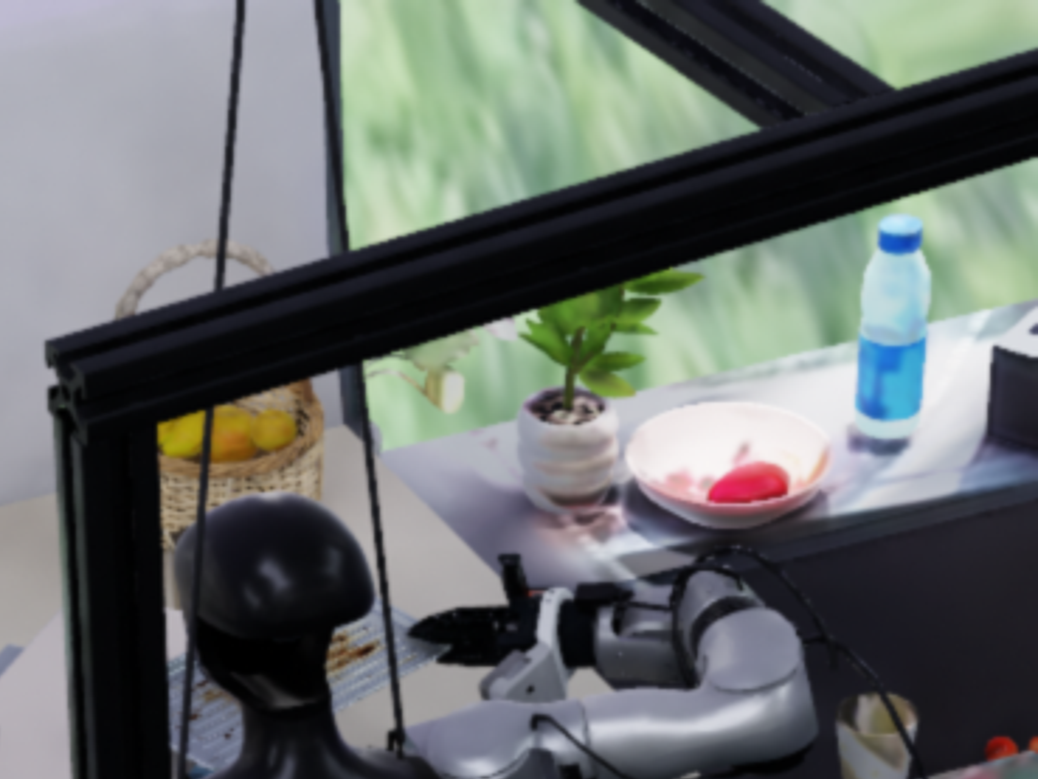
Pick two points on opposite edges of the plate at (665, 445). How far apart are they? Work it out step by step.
Real span ≈ 18.6 cm
Opposite edges: (630, 465), (832, 465)
Span in the image = 832 − 630 = 202 px
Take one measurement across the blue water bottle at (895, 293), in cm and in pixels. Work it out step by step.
Real span ≈ 22.1 cm
Opposite edges: (886, 438), (901, 214)
Span in the image = √((901 − 886)² + (438 − 214)²) = 225 px
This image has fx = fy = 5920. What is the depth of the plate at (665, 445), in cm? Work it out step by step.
Distance = focal length × real span ÷ span in the image = 5920 × 18.6 ÷ 202 = 545.1 cm
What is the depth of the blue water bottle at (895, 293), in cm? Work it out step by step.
Distance = focal length × real span ÷ span in the image = 5920 × 22.1 ÷ 225 = 581.5 cm
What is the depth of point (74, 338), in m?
2.80
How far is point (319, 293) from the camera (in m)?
2.82
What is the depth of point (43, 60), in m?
4.54
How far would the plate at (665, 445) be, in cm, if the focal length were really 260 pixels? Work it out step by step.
Distance = focal length × real span ÷ span in the image = 260 × 18.6 ÷ 202 = 23.9 cm
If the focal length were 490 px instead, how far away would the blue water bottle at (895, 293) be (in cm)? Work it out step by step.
Distance = focal length × real span ÷ span in the image = 490 × 22.1 ÷ 225 = 48.1 cm
